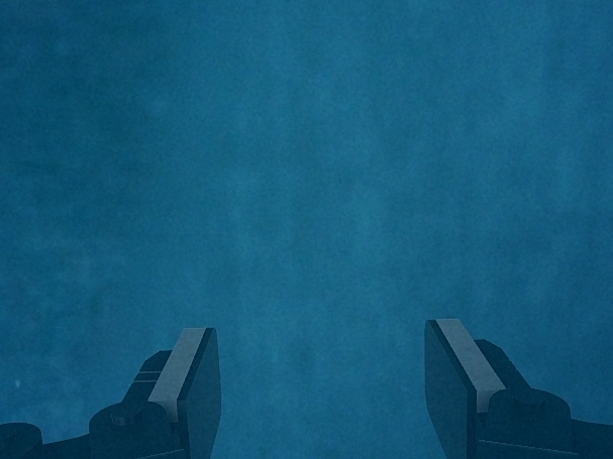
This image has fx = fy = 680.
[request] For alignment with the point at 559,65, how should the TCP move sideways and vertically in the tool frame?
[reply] 10.7 cm to the right; 6.7 cm up.
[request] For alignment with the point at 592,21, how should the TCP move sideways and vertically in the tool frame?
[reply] 11.9 cm to the right; 8.5 cm up.
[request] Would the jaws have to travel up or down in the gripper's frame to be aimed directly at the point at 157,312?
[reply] Down.
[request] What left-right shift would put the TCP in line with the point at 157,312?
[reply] 7.5 cm to the left.
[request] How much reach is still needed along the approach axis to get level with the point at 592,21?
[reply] About 16.3 cm.
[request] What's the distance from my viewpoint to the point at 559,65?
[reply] About 29.4 cm.
